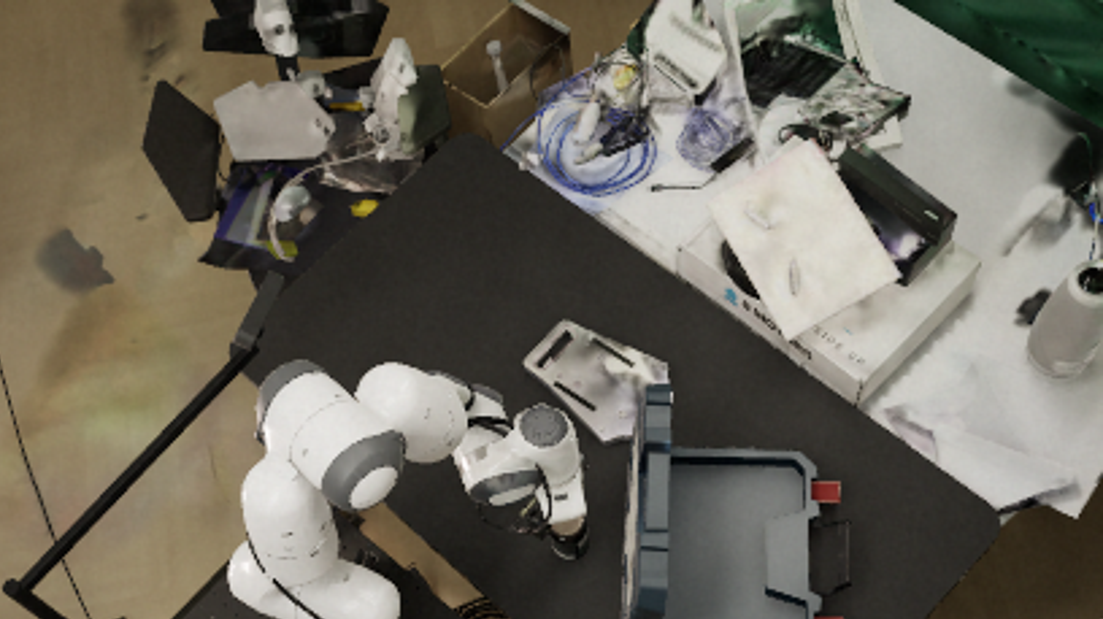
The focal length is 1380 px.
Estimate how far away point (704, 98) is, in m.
2.760
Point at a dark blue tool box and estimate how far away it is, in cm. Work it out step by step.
Location: (682, 525)
Edges: (624, 525), (848, 529)
Size in the image = sqrt((848 - 624)**2 + (529 - 525)**2) = 224 px
True size ~ 37.9 cm
Distance from the camera = focal length * true size / size in the image = 1380 * 37.9 / 224 = 233.5 cm
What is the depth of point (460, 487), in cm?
249.1
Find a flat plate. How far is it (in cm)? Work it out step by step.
Location: (606, 379)
Edges: (568, 408), (627, 346)
Size in the image = sqrt((627 - 568)**2 + (408 - 346)**2) = 86 px
True size ~ 16.2 cm
Distance from the camera = focal length * true size / size in the image = 1380 * 16.2 / 86 = 260.0 cm
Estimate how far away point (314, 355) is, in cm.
266.0
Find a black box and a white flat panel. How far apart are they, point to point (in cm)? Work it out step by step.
Black box: at (920, 231), depth ~ 234.3 cm
White flat panel: at (812, 271), depth ~ 236.6 cm
Offset in the image plane ~ 18.9 cm
Depth offset = 236.6 - 234.3 = 2.3 cm
Straight-line distance = sqrt(offset in the image plane**2 + depth offset**2) = sqrt(18.9**2 + 2.3**2) = 19.0 cm
